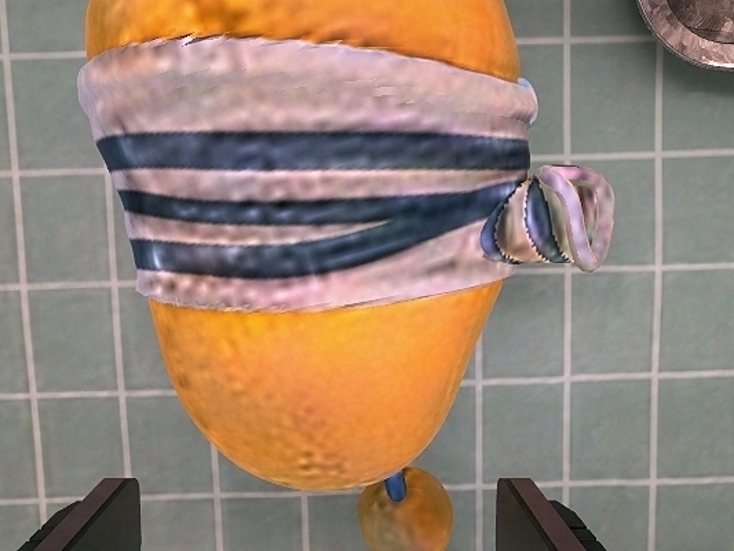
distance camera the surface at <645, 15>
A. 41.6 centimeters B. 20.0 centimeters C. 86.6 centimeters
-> B
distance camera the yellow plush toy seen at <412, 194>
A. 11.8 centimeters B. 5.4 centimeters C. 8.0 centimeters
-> A
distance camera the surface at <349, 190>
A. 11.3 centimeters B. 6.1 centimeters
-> A
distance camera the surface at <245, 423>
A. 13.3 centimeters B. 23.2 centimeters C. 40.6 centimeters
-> A
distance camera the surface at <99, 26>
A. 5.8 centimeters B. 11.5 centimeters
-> B
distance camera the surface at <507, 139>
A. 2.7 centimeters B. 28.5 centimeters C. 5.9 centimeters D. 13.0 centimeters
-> D
